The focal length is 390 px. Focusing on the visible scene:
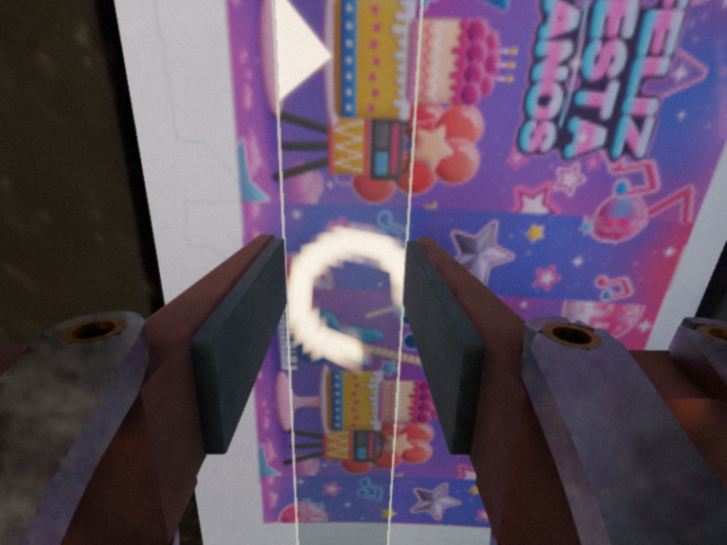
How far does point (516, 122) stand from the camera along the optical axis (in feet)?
0.441

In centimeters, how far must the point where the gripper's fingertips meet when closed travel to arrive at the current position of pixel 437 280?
3.9

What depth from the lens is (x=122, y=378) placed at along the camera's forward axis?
0.115ft

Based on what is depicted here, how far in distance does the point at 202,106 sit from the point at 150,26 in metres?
0.026

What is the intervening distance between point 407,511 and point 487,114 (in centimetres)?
20.2

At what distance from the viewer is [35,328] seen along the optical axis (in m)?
0.172

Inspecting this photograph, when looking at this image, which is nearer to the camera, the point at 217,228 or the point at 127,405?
the point at 127,405

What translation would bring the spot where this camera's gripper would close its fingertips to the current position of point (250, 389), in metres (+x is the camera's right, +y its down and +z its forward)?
(-0.016, 0.022, -0.039)

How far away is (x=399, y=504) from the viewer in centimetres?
20.8

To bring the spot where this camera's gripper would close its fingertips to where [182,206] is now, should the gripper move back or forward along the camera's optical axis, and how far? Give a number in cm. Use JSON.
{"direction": "forward", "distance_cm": 3.0}

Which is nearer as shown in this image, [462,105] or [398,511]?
[462,105]

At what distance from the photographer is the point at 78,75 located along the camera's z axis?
13.3 centimetres

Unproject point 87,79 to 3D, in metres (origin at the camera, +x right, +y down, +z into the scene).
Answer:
(-0.096, -0.067, 0.134)

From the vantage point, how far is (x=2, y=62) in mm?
132

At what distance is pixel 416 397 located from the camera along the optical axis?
0.593 feet

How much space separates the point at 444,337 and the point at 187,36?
0.123m

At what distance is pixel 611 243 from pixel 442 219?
6.7cm

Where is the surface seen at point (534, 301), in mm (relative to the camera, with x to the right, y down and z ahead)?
(71, 12, 160)

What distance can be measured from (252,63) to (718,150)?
0.162m

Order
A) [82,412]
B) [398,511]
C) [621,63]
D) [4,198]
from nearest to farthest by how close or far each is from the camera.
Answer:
[82,412] < [621,63] < [4,198] < [398,511]

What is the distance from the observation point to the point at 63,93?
0.445 ft

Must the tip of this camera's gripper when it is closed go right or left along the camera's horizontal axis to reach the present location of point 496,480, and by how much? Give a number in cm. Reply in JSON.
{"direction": "right", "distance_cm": 2.2}

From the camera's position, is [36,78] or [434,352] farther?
[36,78]

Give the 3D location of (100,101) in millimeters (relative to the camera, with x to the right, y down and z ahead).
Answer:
(-93, -61, 137)

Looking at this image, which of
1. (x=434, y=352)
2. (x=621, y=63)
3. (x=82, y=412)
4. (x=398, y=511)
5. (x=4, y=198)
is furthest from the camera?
(x=398, y=511)

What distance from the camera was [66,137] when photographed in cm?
14.1

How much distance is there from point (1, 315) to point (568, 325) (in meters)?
0.222
